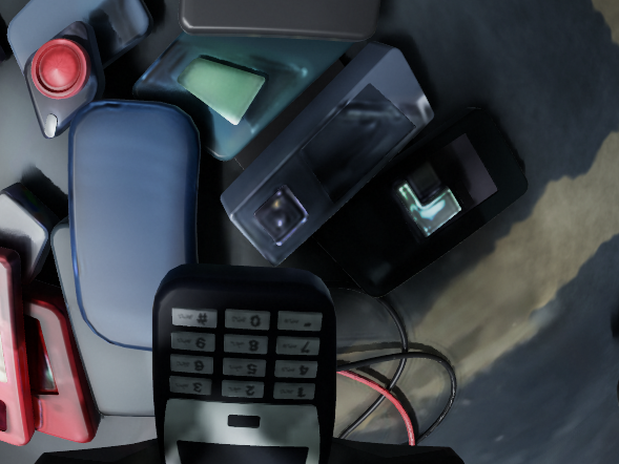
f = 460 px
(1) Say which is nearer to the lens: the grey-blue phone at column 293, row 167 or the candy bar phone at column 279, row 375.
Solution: candy bar phone
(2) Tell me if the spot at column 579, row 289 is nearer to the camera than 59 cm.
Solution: yes
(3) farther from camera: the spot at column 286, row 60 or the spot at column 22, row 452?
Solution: spot at column 22, row 452
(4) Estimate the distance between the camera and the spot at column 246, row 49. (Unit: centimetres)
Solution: 18
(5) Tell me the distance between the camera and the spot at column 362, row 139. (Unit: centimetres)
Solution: 19
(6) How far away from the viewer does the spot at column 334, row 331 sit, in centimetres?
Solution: 13
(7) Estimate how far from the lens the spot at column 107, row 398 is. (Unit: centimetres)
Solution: 22
